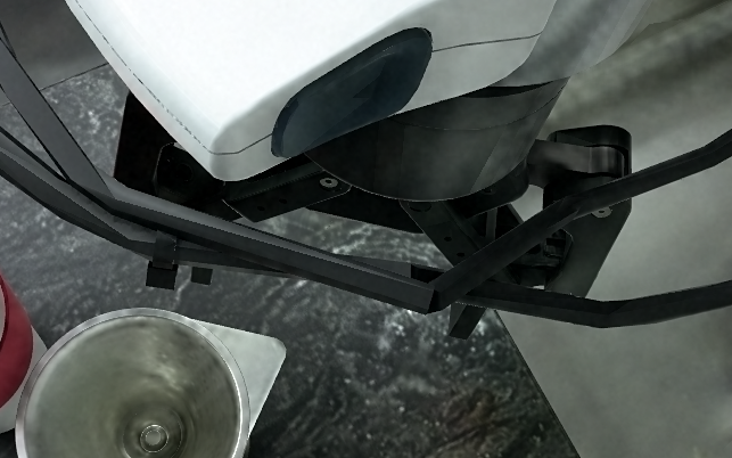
The z-distance from the camera to the surface at (3, 428) is 55cm.
The camera is separated from the silver metal coffee dripper @ (147, 381) by 53cm.
Between the surface at (2, 397) and the silver metal coffee dripper @ (147, 381), the distance is 7cm.
Of the surface at (104, 76) and the surface at (457, 100), the more distant from the viewpoint is the surface at (104, 76).
Checking the surface at (661, 428) against the surface at (2, 397), the one with less depth is the surface at (2, 397).
Between the surface at (163, 322) and the surface at (649, 261), the object deeper in the scene is the surface at (649, 261).
The distance separating the surface at (649, 261) and the surface at (3, 428) is roughly 47cm.
